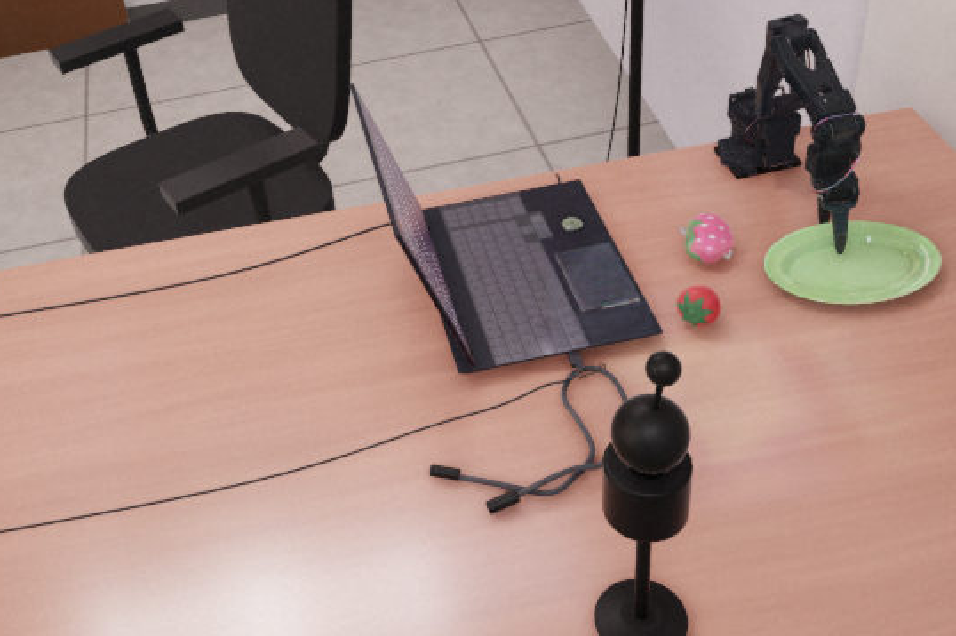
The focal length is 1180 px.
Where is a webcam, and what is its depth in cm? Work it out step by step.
Position in the image: (649, 473)
Endpoints: (602, 491), (690, 494)
Size in pixels = sqrt((690 - 602)^2 + (494 - 491)^2) = 88 px
True size ≈ 7.4 cm
Distance = focal length * true size / size in pixels = 1180 * 7.4 / 88 = 99.2 cm
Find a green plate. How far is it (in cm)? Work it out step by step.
Position in the image: (912, 265)
Endpoints: (764, 262), (941, 262)
Size in pixels = 941 - 764 = 177 px
True size ≈ 21.8 cm
Distance = focal length * true size / size in pixels = 1180 * 21.8 / 177 = 145.3 cm
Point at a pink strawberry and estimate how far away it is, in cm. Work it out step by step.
Position in the image: (713, 228)
Endpoints: (701, 213), (714, 261)
Size in pixels = sqrt((714 - 701)^2 + (261 - 213)^2) = 50 px
True size ≈ 6.9 cm
Distance = focal length * true size / size in pixels = 1180 * 6.9 / 50 = 162.8 cm
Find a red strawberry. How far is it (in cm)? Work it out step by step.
Position in the image: (704, 311)
Endpoints: (677, 305), (720, 305)
Size in pixels = 720 - 677 = 43 px
True size ≈ 5.2 cm
Distance = focal length * true size / size in pixels = 1180 * 5.2 / 43 = 142.7 cm
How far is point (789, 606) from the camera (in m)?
1.152
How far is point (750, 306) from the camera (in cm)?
149.3
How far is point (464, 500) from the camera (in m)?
1.296
